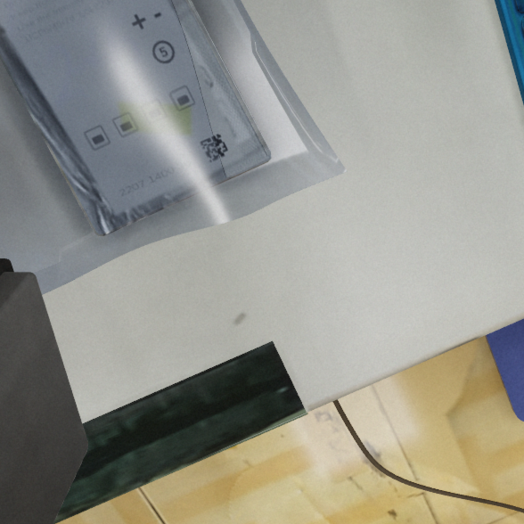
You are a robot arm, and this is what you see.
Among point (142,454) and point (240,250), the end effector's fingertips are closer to point (240,250).
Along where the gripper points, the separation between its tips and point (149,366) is 7.7 centimeters.
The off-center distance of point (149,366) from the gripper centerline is 6.0 centimeters left.
